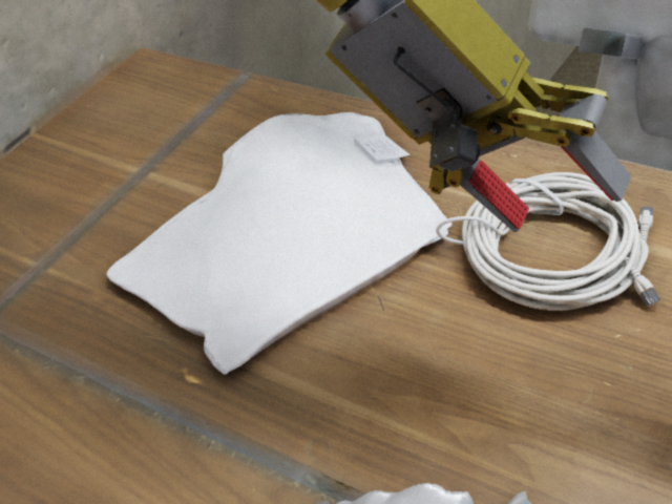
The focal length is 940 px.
depth at the white towel at 265,243 (centimetres): 93.0
the white coiled cable at 546,288 depth value (centimetres): 82.7
measured depth of the surface at 67,383 (centimetres): 90.3
deeper of the surface at 101,171 and the surface at 121,457: surface at 101,171
